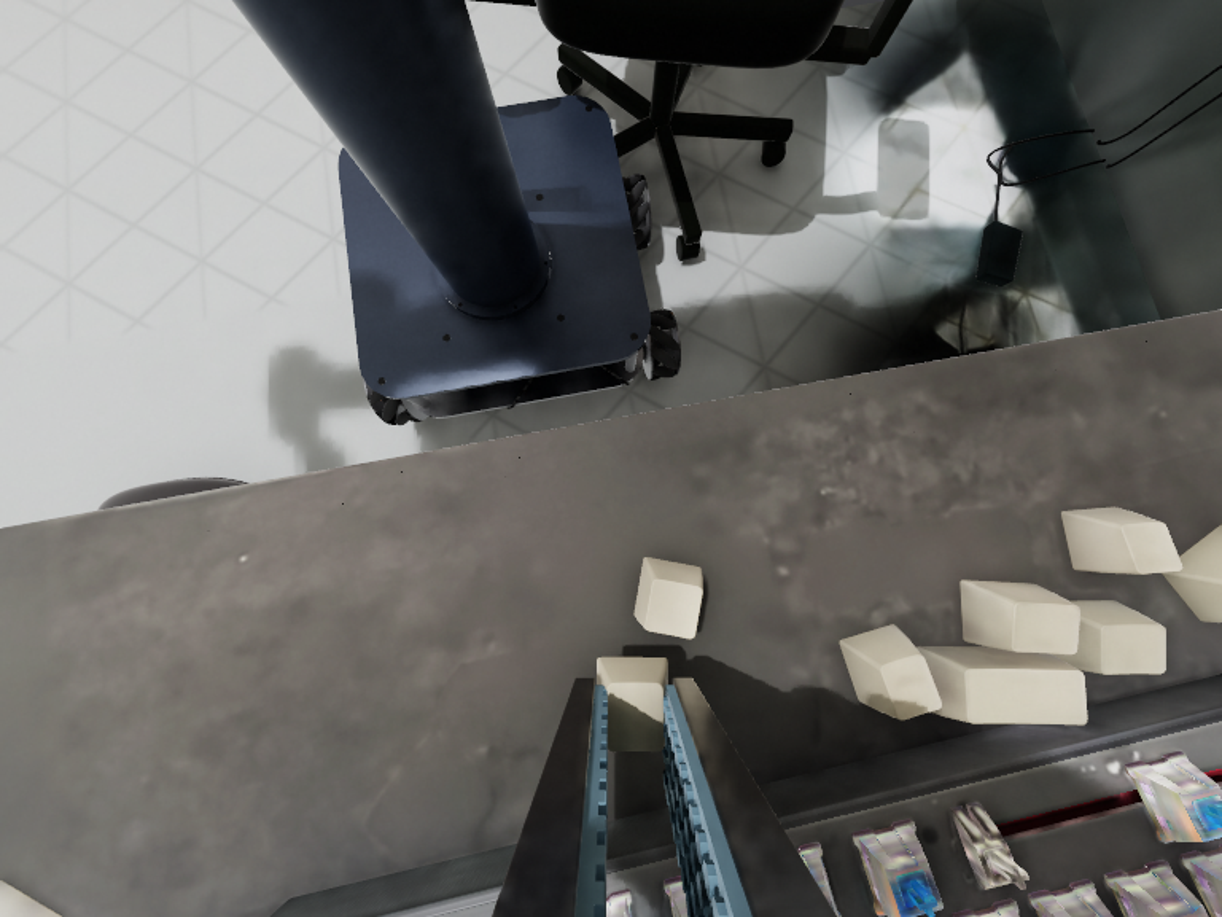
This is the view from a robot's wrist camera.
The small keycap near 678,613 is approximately 1.8 centimetres in width.
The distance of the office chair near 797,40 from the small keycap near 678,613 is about 78.0 centimetres.
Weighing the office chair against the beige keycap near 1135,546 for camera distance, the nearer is the beige keycap.
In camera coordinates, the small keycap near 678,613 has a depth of 9.9 centimetres.
